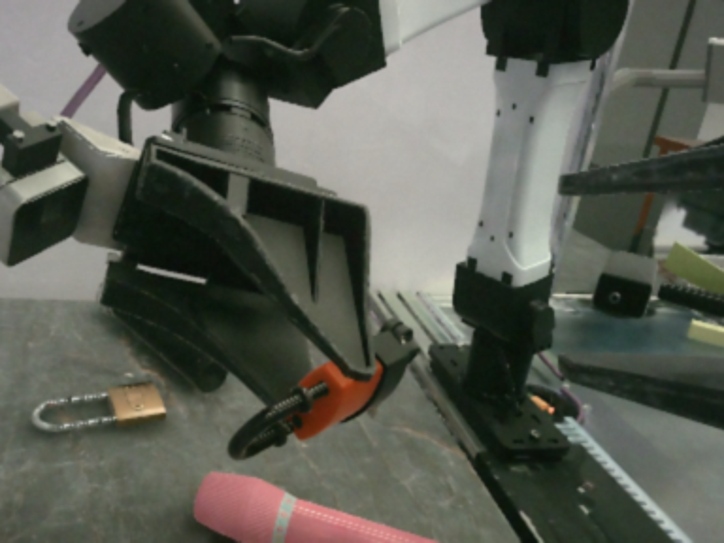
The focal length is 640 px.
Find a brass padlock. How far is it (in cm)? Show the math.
Pixel: (140, 404)
Opposite edges: (32, 418), (161, 400)
Apparent size = sqrt((161 - 32)**2 + (418 - 400)**2) = 130 px
Actual size ~ 11.5 cm
Distance from the camera = focal length * actual size / apparent size = 640 * 11.5 / 130 = 56.6 cm
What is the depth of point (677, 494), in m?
0.571
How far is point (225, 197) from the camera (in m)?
0.261
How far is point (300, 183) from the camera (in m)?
0.299
